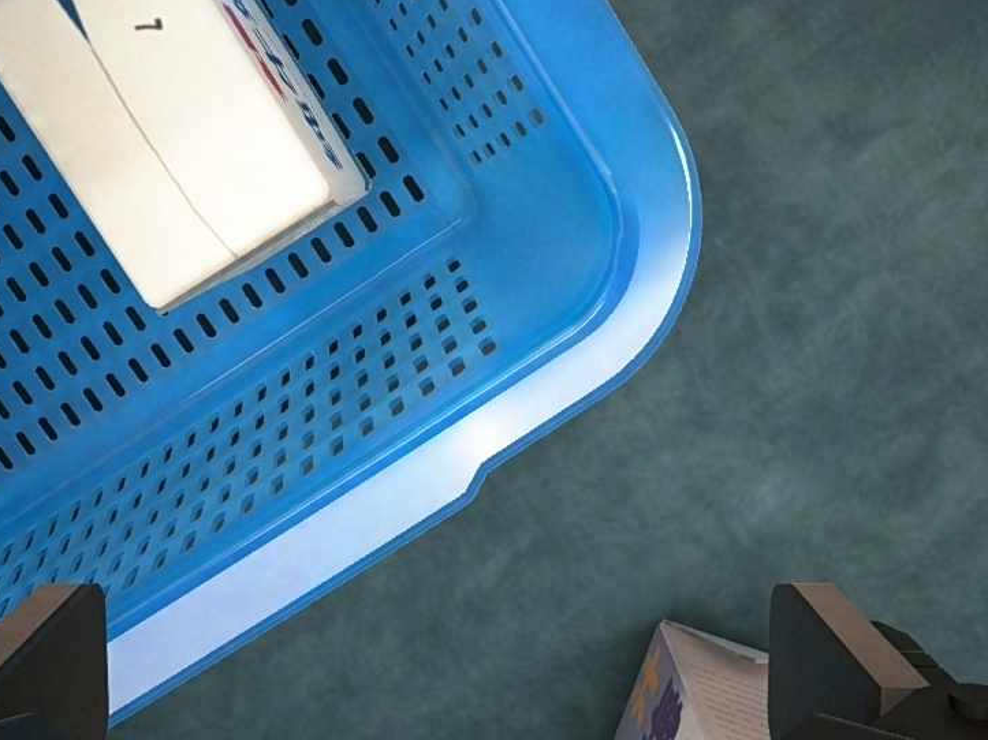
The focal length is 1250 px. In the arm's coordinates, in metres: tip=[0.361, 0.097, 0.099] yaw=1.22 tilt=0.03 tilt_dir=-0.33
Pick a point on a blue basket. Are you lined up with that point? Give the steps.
Blue basket: at (525, 234)
Spot straight below the gripper: (446, 493)
Offset right in the picture ≈ 0.018 m
Offset up in the picture ≈ 0.046 m
Picture right, in the arm's axes = (cos(yaw), sin(yaw)) = (cos(1.22), sin(1.22)) = (0.344, 0.939)
Picture up, in the arm's axes = (-sin(yaw), cos(yaw)) = (-0.939, 0.344)
Move = offset right · picture right + offset up · picture up = 0.018 · (0.344, 0.939) + 0.046 · (-0.939, 0.344) = (-0.037, 0.033) m
Target = tip + move = (0.361, 0.097) + (-0.037, 0.033) = (0.324, 0.130) m
Distance to move = √((-0.037)² + 0.033²) = 0.050 m
Lined up (within 0.02 m)? 0.050 ≥ 0.02, so no
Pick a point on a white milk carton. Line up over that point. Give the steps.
White milk carton: at (175, 43)
Spot straight below the gripper: (446, 493)
Offset right in the picture ≈ -0.048 m
Offset up in the picture ≈ 0.085 m
Picture right, in the arm's axes = (cos(yaw), sin(yaw)) = (cos(1.22), sin(1.22)) = (0.344, 0.939)
Picture up, in the arm's axes = (-sin(yaw), cos(yaw)) = (-0.939, 0.344)
Move = offset right · picture right + offset up · picture up = -0.048 · (0.344, 0.939) + 0.085 · (-0.939, 0.344) = (-0.096, -0.016) m
Target = tip + move = (0.361, 0.097) + (-0.096, -0.016) = (0.265, 0.081) m
Distance to move = √((-0.096)² + (-0.016)²) = 0.097 m
Lined up before the move (within 0.02 m)? 0.097 ≥ 0.02, so no
